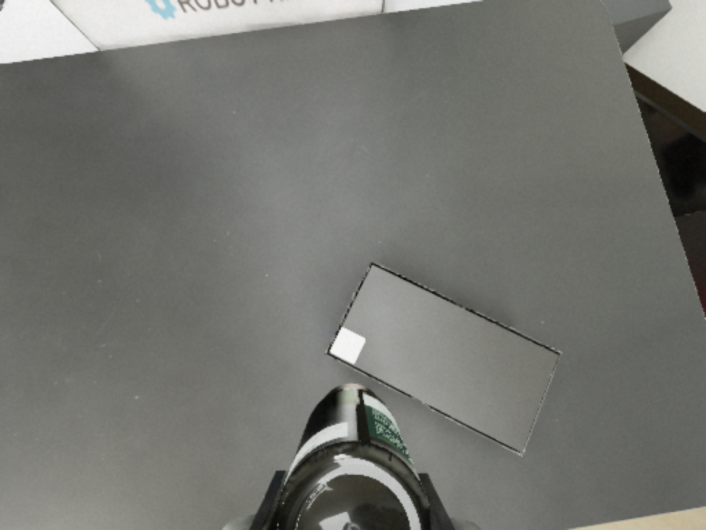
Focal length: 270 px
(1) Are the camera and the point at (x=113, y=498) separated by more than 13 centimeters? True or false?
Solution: True.
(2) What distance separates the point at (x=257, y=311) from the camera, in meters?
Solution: 0.34 meters.
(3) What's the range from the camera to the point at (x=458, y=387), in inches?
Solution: 10 inches.
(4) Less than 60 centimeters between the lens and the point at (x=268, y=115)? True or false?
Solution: True.
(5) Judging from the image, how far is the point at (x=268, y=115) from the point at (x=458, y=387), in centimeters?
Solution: 40 centimeters.
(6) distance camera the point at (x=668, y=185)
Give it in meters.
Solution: 0.97 meters.
